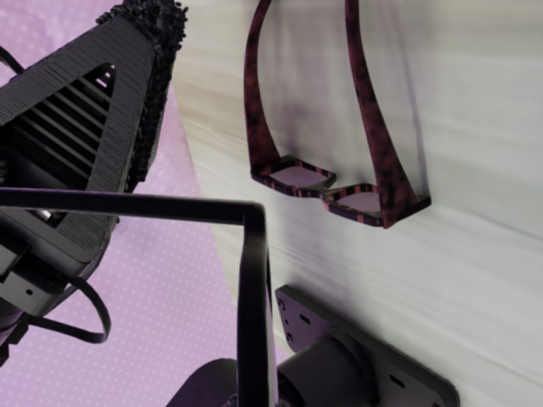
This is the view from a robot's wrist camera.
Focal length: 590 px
1. Compute the depth of the point at (312, 374) in camera coordinates. (Unit: millimetres)
Roughly 428 millimetres.
2. Compute the depth of the point at (429, 27) in camera coordinates. (Unit: millimetres)
Roughly 284 millimetres.
3. Compute the depth of the tortoiseshell glasses at (293, 174) in camera coordinates. (Unit: millimetres)
Roughly 427 millimetres.
4. Compute the depth of the point at (184, 108) in camera coordinates. (Unit: millimetres)
Roughly 580 millimetres.
5. Compute the depth of the point at (397, 39) in camera coordinates. (Unit: millimetres)
Roughly 304 millimetres.
6. Compute the depth of the point at (431, 362) in camera coordinates. (Unit: millimetres)
Roughly 394 millimetres.
